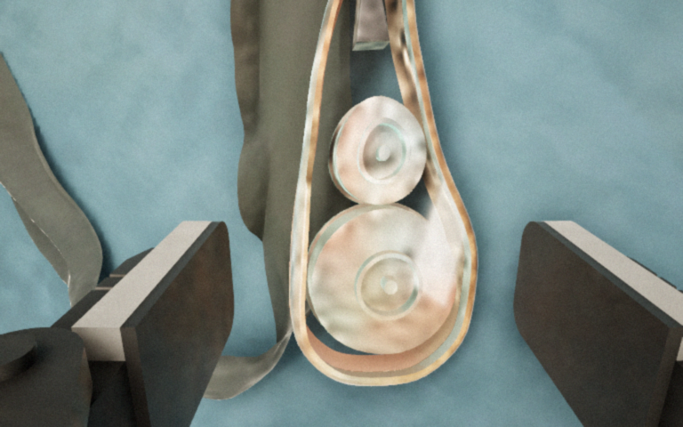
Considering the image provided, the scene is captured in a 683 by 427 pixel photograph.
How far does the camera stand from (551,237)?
72 millimetres

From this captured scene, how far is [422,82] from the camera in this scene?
0.282 ft

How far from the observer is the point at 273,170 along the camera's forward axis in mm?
110

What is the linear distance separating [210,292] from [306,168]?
0.027 metres

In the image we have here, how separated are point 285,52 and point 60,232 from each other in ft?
0.287

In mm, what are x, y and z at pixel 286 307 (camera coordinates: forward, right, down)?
(117, -14, 24)

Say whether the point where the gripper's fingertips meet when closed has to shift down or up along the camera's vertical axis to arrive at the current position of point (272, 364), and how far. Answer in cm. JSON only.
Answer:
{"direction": "down", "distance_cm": 2.3}

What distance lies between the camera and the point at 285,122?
0.351ft

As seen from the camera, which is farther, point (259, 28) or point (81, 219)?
point (81, 219)

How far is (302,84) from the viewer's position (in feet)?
0.340

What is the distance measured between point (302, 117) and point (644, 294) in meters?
0.075

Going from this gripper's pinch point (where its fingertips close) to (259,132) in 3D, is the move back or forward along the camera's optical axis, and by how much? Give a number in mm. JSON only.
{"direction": "forward", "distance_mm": 27}

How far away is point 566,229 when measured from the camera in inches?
2.94

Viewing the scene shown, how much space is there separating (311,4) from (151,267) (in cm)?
6.9

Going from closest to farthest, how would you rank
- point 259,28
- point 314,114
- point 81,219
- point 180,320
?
point 180,320 < point 314,114 < point 259,28 < point 81,219

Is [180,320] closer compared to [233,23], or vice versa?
[180,320]

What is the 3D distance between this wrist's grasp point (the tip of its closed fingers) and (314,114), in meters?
0.032

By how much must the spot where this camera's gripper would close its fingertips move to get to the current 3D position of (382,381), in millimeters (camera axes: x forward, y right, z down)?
(5, 2, 21)

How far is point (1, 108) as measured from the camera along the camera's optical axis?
0.137m

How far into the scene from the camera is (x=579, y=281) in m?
0.064

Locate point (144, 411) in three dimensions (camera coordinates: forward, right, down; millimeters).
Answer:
(50, -22, 22)

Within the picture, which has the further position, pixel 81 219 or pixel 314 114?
pixel 81 219

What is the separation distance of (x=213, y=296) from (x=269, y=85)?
5.5cm

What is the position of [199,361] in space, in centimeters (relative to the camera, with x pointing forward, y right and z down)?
(6.7, -2.1, 2.2)

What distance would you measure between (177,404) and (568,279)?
57 mm

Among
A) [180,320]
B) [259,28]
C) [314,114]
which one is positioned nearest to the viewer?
[180,320]

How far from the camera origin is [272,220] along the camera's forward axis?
0.111m
